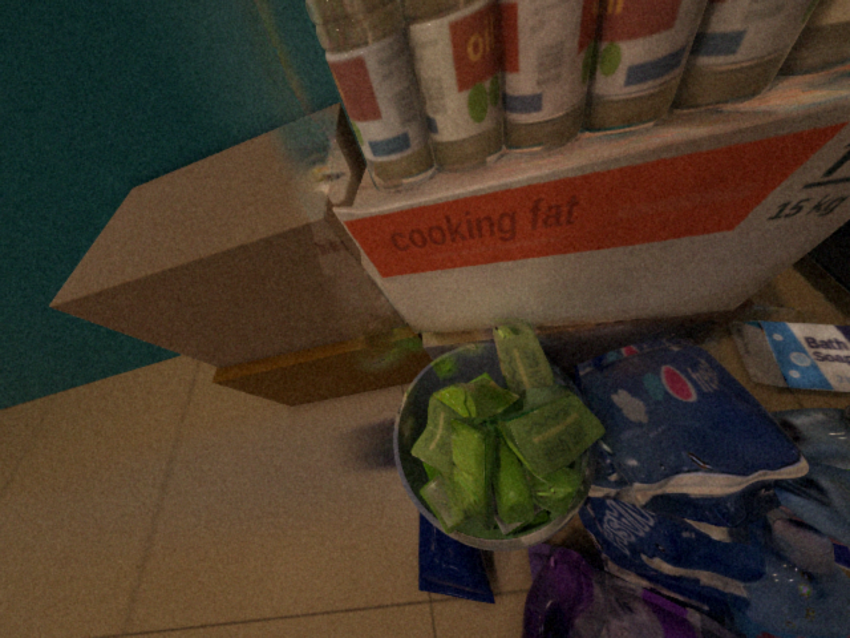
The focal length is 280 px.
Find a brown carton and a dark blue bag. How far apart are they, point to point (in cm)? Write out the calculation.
Brown carton: pixel (307, 383), depth ≈ 49.4 cm
Dark blue bag: pixel (705, 453), depth ≈ 21.5 cm
Offset in the image plane ≈ 42.4 cm
Depth offset = 49.4 - 21.5 = 27.9 cm
Distance = sqrt(offset in the image plane^2 + depth offset^2) = sqrt(42.4^2 + 27.9^2) = 50.8 cm
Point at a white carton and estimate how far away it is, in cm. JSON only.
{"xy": [450, 250], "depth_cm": 22.3}
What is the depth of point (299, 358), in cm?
42.1
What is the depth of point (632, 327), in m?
0.329
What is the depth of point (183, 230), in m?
0.284
